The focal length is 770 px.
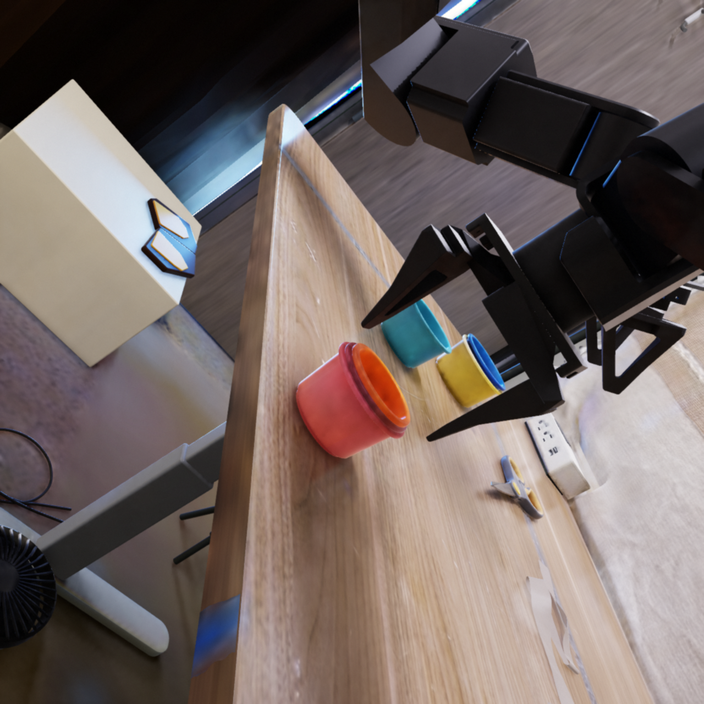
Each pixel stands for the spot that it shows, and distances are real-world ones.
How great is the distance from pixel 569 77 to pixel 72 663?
193.1cm

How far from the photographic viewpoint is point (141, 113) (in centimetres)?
212.3

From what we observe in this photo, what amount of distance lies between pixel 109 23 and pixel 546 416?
153.8 cm

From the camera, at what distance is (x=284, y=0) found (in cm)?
200.6

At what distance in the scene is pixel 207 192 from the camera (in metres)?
2.265

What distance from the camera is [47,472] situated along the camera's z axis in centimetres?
155.6

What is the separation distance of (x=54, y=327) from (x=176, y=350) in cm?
53.0

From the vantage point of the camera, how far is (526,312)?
0.422m

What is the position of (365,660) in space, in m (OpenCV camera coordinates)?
(0.006, 0.148, 0.370)

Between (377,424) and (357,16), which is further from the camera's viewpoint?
(357,16)

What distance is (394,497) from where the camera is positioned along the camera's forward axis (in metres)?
0.534

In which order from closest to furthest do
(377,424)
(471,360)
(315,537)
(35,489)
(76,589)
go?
(315,537) → (377,424) → (471,360) → (76,589) → (35,489)

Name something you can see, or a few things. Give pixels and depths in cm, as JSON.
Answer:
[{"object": "grey scissors", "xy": [511, 470], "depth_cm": 90.2}, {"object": "orange cup", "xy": [399, 414], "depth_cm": 49.0}, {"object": "pale strip", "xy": [544, 608], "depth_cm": 68.2}, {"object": "cream box", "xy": [60, 256], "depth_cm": 173.3}, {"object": "pink cup", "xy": [340, 423], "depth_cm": 45.8}, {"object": "white power socket box", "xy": [571, 470], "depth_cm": 119.0}]

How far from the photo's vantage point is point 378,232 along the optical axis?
1098 millimetres

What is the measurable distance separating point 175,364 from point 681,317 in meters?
1.444

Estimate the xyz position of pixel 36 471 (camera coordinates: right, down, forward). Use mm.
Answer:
(-628, 237, 1532)

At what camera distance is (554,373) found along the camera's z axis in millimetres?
418

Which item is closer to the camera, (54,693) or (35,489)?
(54,693)
